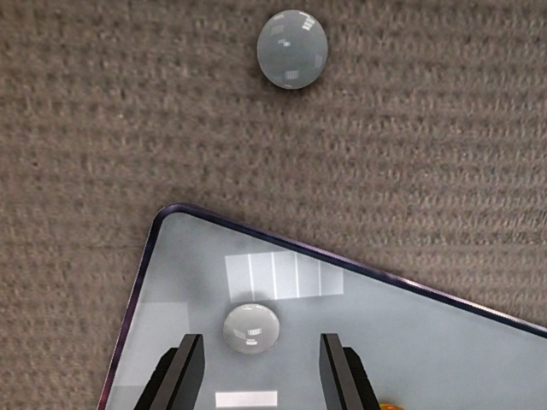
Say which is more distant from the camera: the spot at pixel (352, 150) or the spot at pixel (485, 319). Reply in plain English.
Ranking the spot at pixel (352, 150) and the spot at pixel (485, 319) by depth, the farther comes out as the spot at pixel (485, 319).
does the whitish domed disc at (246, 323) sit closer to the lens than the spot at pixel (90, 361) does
yes
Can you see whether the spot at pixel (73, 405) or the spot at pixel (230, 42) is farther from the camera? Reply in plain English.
Out of the spot at pixel (73, 405) and the spot at pixel (230, 42), the one further from the camera is the spot at pixel (73, 405).
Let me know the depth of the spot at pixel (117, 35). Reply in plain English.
Seen from the camera, the spot at pixel (117, 35) lies at a depth of 11.2 cm.
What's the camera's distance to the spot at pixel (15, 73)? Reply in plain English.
The depth of the spot at pixel (15, 73) is 11.5 cm.
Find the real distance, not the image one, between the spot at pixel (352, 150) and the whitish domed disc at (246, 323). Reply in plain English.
The segment joining the spot at pixel (352, 150) and the whitish domed disc at (246, 323) has a length of 9.9 cm.
